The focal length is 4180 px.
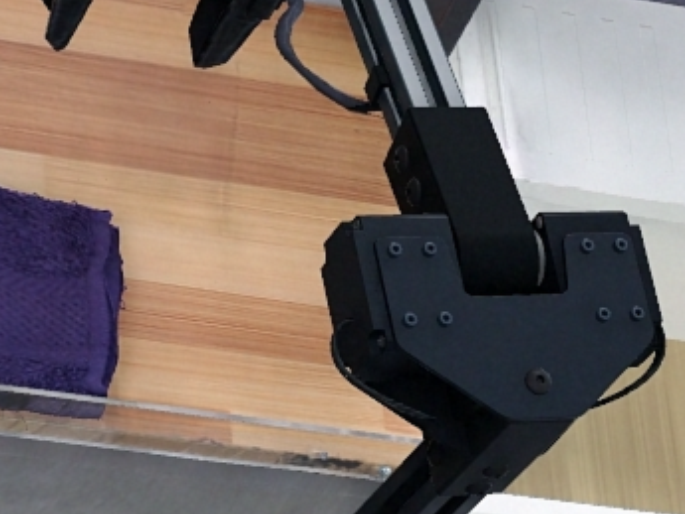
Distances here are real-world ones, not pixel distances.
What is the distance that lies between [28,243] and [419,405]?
469mm

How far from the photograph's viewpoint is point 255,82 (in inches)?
73.67

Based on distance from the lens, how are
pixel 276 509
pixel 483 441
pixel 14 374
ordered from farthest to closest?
pixel 276 509, pixel 14 374, pixel 483 441

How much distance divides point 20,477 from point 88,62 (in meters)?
0.19

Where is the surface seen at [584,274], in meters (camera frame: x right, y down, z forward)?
(0.077, 0.006, 1.323)

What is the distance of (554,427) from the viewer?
1303mm

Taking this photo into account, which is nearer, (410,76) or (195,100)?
(410,76)

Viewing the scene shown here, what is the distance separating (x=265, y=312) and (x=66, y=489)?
0.12m

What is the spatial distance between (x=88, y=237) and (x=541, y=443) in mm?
487

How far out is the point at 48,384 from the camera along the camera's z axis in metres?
1.72

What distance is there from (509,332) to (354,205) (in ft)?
1.80

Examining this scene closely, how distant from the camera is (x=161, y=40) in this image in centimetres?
186.7

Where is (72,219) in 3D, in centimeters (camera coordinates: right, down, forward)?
(-11.4, -1.6, 177.1)

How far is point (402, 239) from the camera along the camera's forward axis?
4.279 ft

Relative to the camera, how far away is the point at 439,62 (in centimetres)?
137.4

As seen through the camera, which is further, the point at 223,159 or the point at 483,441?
the point at 223,159

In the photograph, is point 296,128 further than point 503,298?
Yes

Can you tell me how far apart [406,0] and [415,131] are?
66 mm

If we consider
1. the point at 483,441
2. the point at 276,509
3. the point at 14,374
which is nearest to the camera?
the point at 483,441

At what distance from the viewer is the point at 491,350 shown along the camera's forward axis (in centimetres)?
129.8

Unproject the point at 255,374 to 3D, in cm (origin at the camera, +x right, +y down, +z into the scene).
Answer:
(-3.7, 5.0, 177.4)

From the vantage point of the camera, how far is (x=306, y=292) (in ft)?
5.94

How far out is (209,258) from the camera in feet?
5.92
